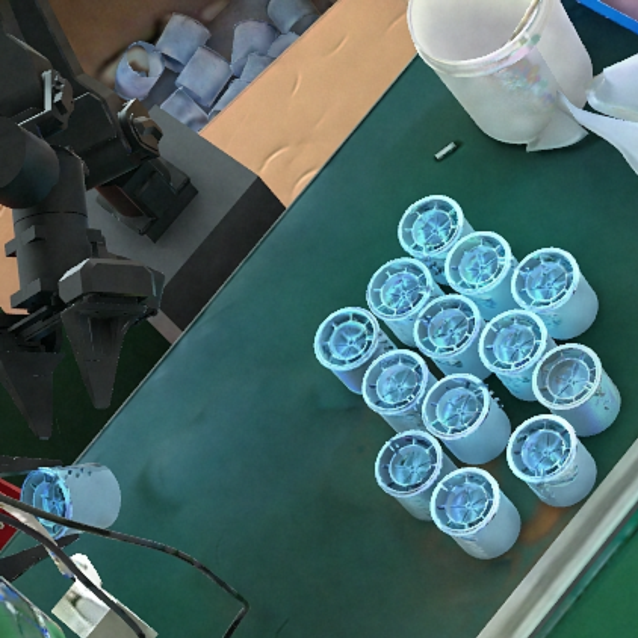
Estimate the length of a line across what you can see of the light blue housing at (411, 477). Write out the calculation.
Actual span ≈ 5.2 cm
Endpoints: (395, 497), (440, 446)
Apparent span = √((440 − 395)² + (497 − 446)²) = 68 px
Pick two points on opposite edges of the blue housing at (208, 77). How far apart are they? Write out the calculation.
Actual span ≈ 4.9 cm
Endpoints: (187, 64), (222, 87)
Apparent span = √((222 − 187)² + (87 − 64)²) = 42 px
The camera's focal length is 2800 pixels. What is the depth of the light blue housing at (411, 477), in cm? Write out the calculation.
Distance = focal length × actual span ÷ apparent span = 2800 × 5.2 ÷ 68 = 214.1 cm
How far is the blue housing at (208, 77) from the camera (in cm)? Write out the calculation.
Distance = focal length × actual span ÷ apparent span = 2800 × 4.9 ÷ 42 = 326.7 cm
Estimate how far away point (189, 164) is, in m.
2.405
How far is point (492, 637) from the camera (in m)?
2.088
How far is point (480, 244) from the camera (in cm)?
220.2
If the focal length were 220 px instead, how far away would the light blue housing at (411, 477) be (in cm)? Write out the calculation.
Distance = focal length × actual span ÷ apparent span = 220 × 5.2 ÷ 68 = 16.8 cm
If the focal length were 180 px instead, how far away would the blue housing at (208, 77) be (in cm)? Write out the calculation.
Distance = focal length × actual span ÷ apparent span = 180 × 4.9 ÷ 42 = 21.0 cm
